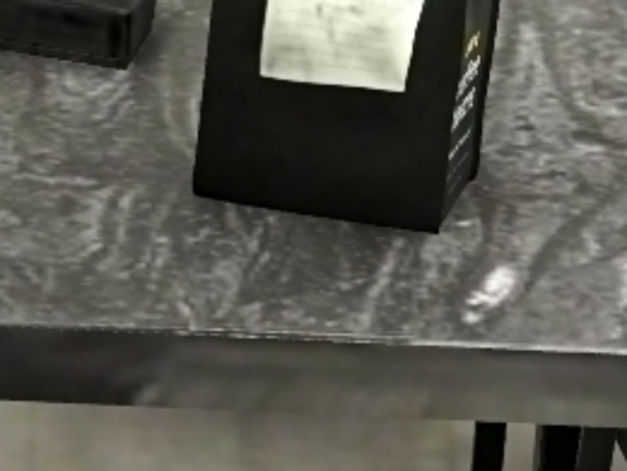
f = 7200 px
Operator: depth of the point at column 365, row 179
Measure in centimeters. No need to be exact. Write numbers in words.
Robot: Three hundred thirty-two centimetres.
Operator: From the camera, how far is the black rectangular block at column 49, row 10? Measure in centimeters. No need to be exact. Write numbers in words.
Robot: Three hundred forty-six centimetres.
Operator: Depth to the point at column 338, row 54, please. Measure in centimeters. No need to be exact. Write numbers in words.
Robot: Three hundred thirty centimetres.
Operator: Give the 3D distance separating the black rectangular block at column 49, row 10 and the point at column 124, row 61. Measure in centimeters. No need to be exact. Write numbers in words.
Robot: Four centimetres.
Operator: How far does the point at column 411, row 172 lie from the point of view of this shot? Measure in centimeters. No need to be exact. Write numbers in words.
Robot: Three hundred thirty-two centimetres.
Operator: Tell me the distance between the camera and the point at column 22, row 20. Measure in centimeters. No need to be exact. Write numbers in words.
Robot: Three hundred forty-six centimetres.
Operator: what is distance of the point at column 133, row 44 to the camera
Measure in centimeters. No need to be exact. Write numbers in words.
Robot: Three hundred forty-seven centimetres.
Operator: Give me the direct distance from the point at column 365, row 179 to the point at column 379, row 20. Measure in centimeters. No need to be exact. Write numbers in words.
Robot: Eight centimetres.
